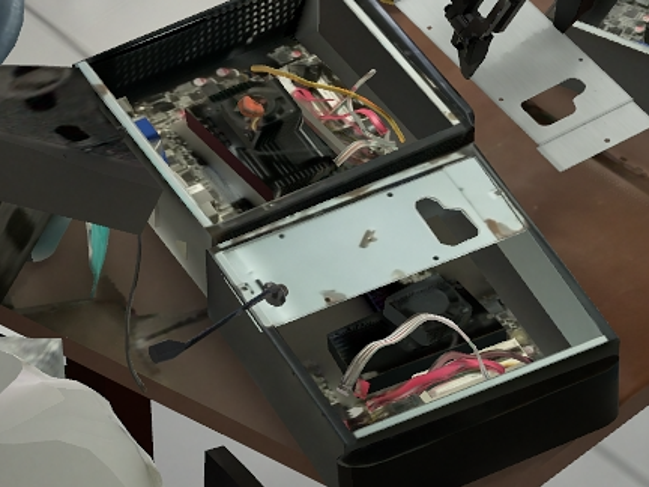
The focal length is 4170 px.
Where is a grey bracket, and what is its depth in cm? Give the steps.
Location: (380, 233)
Edges: (248, 290), (499, 193)
Span in pixels = sqrt((499 - 248)^2 + (290 - 193)^2) = 269 px
Physical span: about 18.3 cm
Depth = focal length * physical span / span in pixels = 4170 * 18.3 / 269 = 283.7 cm
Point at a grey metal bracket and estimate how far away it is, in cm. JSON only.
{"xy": [532, 65], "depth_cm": 263.3}
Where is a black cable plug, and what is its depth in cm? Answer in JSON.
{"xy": [178, 347], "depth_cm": 246.7}
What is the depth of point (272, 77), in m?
2.85
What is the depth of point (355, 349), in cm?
266.3
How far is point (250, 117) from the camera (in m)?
2.79
